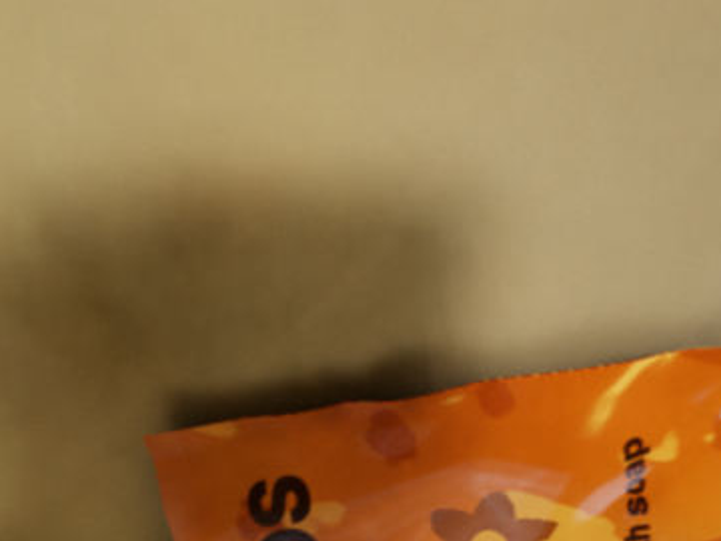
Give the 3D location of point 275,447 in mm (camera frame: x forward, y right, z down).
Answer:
(100, -11, 24)

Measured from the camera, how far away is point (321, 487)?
0.099 m

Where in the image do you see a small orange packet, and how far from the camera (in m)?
(623, 461), 0.089 m

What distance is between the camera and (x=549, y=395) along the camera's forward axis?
0.298 feet

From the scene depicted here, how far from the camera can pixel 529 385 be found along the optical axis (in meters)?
0.092

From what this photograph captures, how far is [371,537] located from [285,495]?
13mm

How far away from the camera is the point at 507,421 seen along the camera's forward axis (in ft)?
0.301

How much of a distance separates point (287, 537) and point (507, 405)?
0.114ft

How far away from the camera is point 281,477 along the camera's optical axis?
0.100 m

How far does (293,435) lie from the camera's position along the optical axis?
0.099 metres

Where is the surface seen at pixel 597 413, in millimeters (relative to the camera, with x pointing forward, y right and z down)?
(89, 30, 19)

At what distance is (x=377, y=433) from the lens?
0.096 m

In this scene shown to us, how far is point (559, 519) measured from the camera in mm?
92
